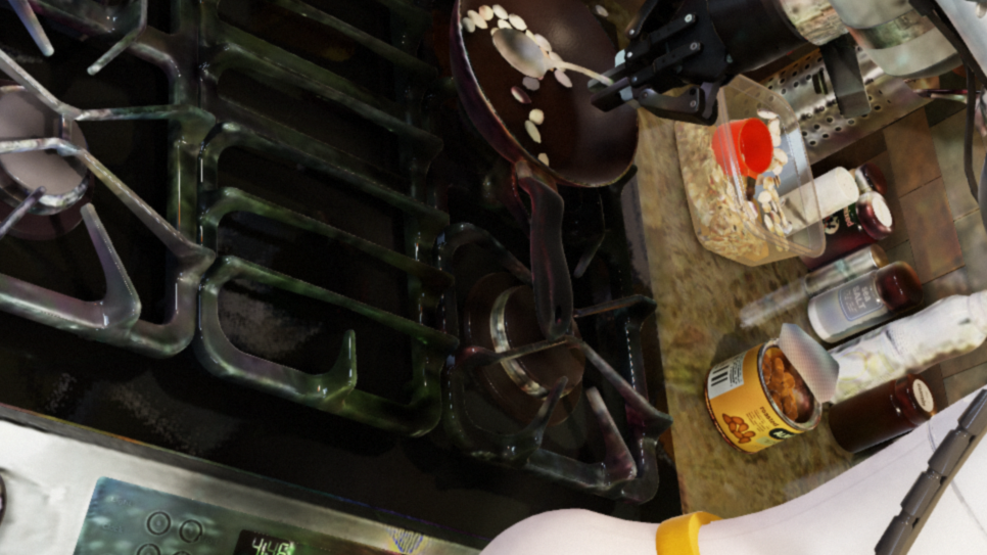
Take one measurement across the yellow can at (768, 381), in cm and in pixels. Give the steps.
Physical span ≈ 8.2 cm
Edge pixels: (749, 349), (799, 433)
Span in pixels = √((799 - 749)² + (433 - 349)²) = 98 px
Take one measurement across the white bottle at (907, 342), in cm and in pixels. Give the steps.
Physical span ≈ 5.1 cm
Edge pixels: (897, 320), (921, 371)
Span in pixels = √((921 - 897)² + (371 - 320)²) = 56 px
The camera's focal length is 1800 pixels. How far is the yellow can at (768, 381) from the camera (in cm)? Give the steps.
Distance = focal length · physical span / span in pixels = 1800 · 8.2 / 98 = 150.6 cm
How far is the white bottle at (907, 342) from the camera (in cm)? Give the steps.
Distance = focal length · physical span / span in pixels = 1800 · 5.1 / 56 = 163.9 cm
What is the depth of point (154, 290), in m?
1.15
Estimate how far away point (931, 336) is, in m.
1.61
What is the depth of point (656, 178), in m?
1.64
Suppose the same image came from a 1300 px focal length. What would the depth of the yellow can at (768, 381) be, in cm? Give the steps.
Distance = focal length · physical span / span in pixels = 1300 · 8.2 / 98 = 108.8 cm
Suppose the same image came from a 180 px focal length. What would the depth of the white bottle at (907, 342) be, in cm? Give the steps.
Distance = focal length · physical span / span in pixels = 180 · 5.1 / 56 = 16.4 cm
